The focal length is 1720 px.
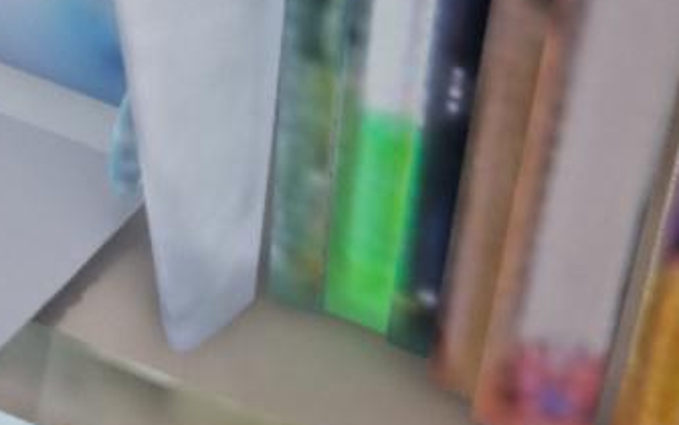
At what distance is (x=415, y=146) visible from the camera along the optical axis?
475mm

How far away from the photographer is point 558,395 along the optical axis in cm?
47.5

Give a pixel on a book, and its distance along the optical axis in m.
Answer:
(568,251), 0.453 m

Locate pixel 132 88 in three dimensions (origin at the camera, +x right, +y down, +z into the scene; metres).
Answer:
(-0.054, -0.032, 0.448)

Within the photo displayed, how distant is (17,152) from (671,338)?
20.1cm

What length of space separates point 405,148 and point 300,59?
39 mm

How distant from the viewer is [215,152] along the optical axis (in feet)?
1.553

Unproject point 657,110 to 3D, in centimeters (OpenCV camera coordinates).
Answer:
(7.9, -2.5, 42.8)

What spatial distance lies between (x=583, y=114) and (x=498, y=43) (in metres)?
0.029

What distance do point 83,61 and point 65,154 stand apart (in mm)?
42

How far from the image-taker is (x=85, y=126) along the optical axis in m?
0.543

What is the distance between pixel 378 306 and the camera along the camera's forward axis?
1.666 ft

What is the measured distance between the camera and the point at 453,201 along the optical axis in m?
0.479

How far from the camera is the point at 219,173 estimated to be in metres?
0.477

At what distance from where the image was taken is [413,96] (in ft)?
1.550
